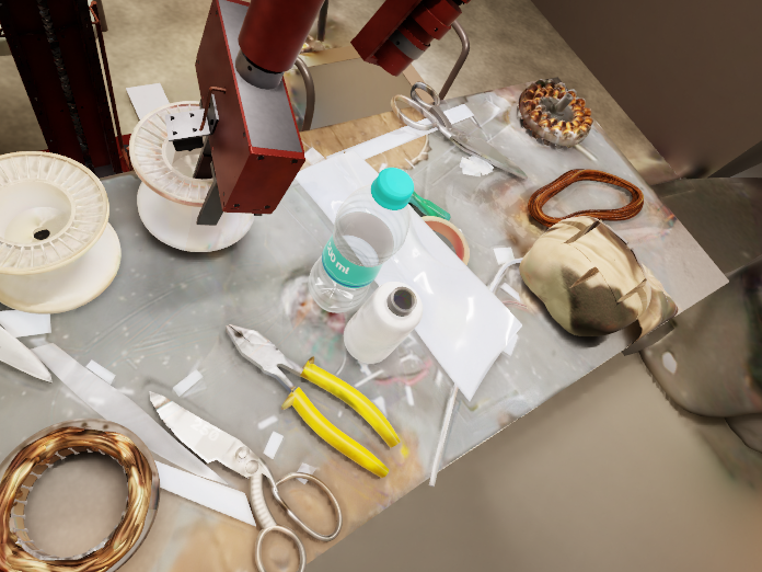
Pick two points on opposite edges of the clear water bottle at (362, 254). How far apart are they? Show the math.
Real size ~ 6.1 cm
Edge pixels: (330, 237), (382, 266)
Apparent size = sqrt((382 - 330)**2 + (266 - 237)**2) = 60 px
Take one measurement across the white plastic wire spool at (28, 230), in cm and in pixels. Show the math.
Real size ~ 16.3 cm
Edge pixels: (9, 153), (50, 313)
Apparent size = sqrt((50 - 9)**2 + (313 - 153)**2) = 165 px
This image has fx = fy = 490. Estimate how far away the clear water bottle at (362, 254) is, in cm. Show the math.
Distance = focal length * real size / apparent size = 490 * 6.1 / 60 = 49.8 cm
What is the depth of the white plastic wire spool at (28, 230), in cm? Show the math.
Distance = focal length * real size / apparent size = 490 * 16.3 / 165 = 48.4 cm
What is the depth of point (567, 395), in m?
1.87
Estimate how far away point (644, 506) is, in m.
1.75
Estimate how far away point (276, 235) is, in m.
0.63
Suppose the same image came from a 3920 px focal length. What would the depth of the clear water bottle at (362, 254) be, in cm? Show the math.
Distance = focal length * real size / apparent size = 3920 * 6.1 / 60 = 398.5 cm
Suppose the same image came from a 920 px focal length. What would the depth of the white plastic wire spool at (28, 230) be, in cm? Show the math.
Distance = focal length * real size / apparent size = 920 * 16.3 / 165 = 90.9 cm
